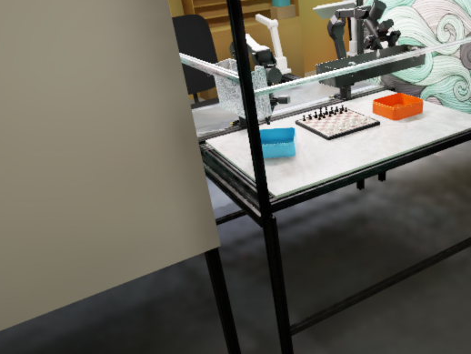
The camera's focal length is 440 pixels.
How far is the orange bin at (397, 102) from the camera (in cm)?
207.1
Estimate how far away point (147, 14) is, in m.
1.051
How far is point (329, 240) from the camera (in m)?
2.641
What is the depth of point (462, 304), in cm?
209.9
